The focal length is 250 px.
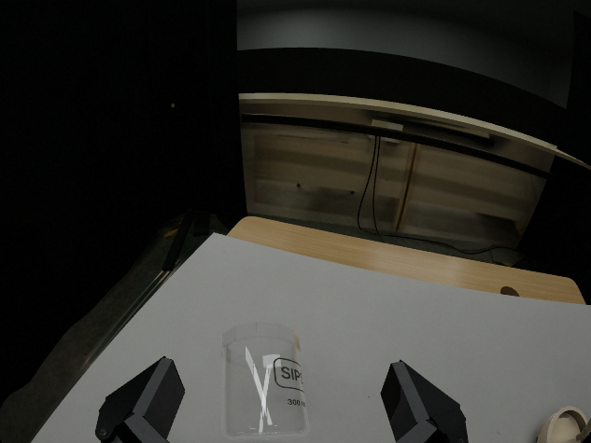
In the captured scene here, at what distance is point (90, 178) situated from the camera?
0.887 metres

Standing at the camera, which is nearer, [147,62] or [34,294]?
[34,294]

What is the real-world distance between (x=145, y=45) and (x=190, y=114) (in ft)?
1.863

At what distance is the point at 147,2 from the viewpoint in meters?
0.873

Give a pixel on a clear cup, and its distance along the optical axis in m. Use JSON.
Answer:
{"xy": [248, 390], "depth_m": 0.160}

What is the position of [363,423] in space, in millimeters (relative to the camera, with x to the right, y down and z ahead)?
(67, 197, 187)

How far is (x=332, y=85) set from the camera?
1196mm

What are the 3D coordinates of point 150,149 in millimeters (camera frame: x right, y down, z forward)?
(-893, -439, 1352)

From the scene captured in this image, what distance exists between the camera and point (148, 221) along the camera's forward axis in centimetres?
143.2

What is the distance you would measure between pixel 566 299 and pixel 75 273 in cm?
167.3

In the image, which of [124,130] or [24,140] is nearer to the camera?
[24,140]

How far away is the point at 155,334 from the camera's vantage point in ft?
0.862

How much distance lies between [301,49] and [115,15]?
1025mm

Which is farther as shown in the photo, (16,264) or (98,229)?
(98,229)

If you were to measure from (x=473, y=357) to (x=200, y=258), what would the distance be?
41.9cm

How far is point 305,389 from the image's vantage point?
22.2 centimetres

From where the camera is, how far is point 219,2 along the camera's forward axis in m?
0.752

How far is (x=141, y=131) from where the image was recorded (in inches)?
48.83
